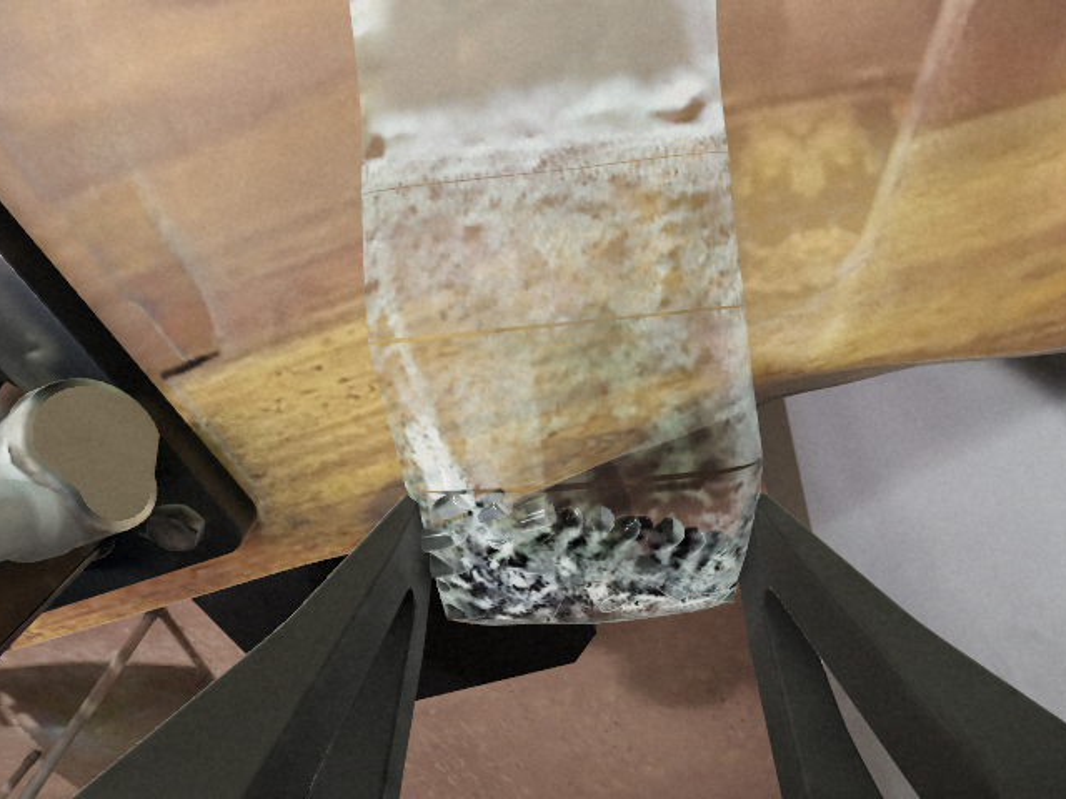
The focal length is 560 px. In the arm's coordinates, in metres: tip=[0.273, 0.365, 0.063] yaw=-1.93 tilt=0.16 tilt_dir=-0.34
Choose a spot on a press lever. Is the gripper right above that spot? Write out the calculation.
Press lever: at (70, 460)
Where the gripper would land: (575, 371)
Offset right in the image: about -0.102 m
Offset up in the image: about 0.000 m
Image right, in the arm's axes = (cos(yaw), sin(yaw)) = (cos(-1.93), sin(-1.93)) = (-0.352, -0.936)
Image up, in the arm's axes = (-sin(yaw), cos(yaw)) = (0.936, -0.352)
Move = offset right * image right + offset up * image up = -0.102 * (-0.352, -0.936) + 0.000 * (0.936, -0.352) = (0.036, 0.095) m
New position = tip + move = (0.273, 0.365) + (0.036, 0.095) = (0.309, 0.460) m
Length of the move = sqrt(0.036^2 + 0.095^2) = 0.102 m
Lined up (within 0.02 m)? 0.102 >= 0.02, so no
